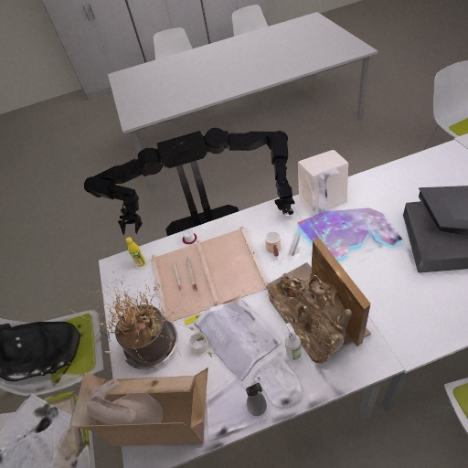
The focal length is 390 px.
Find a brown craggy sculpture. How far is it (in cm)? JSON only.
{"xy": [321, 303], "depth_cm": 161.1}
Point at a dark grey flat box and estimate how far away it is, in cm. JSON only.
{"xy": [421, 236], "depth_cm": 199.2}
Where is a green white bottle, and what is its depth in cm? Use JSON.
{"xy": [291, 353], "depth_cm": 170.1}
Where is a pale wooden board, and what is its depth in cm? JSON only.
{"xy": [237, 267], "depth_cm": 215.6}
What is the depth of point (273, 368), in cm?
173.7
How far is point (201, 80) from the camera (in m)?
3.675
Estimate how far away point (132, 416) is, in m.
1.414
